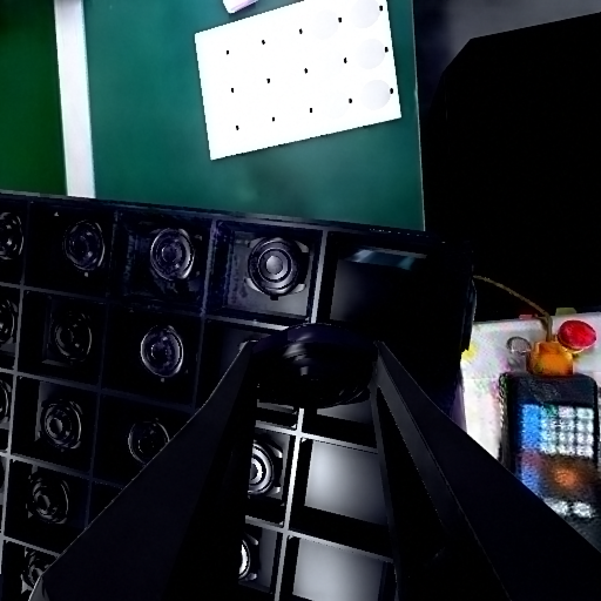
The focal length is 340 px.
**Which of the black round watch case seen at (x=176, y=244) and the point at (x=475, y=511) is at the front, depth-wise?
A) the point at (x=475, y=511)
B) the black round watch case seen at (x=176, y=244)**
A

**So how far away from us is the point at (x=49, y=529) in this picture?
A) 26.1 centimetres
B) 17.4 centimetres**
A

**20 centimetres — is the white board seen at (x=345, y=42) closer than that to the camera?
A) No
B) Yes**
A

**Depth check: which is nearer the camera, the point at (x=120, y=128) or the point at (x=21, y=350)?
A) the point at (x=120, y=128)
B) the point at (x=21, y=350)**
B

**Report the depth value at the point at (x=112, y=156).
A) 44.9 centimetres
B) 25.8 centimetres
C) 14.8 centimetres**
A

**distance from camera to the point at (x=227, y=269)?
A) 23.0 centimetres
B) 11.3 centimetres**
A

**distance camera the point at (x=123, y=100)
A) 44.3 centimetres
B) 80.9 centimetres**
A

